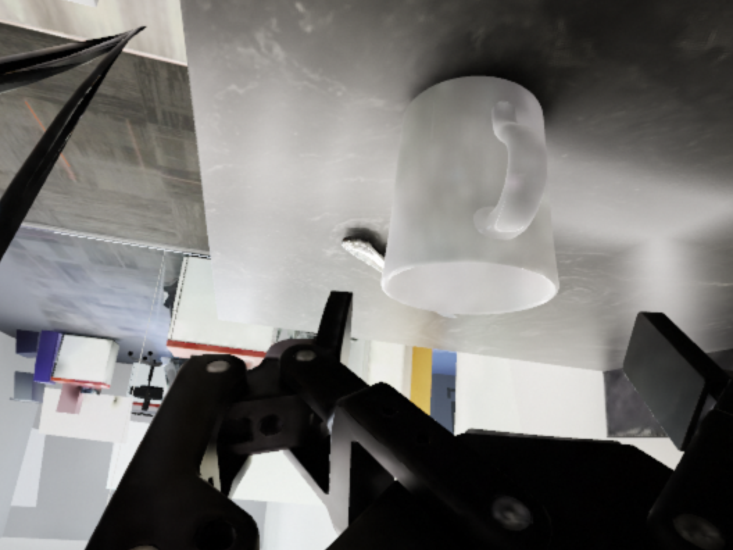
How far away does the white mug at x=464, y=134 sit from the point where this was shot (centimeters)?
About 19.9 cm from the camera.
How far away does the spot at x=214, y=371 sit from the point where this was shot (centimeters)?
About 10.6 cm from the camera.
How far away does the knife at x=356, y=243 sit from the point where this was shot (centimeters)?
About 36.9 cm from the camera.
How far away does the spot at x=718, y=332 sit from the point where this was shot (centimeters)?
About 54.3 cm from the camera.
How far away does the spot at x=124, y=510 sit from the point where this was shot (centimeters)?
About 7.2 cm from the camera.
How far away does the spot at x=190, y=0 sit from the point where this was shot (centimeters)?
About 18.8 cm from the camera.
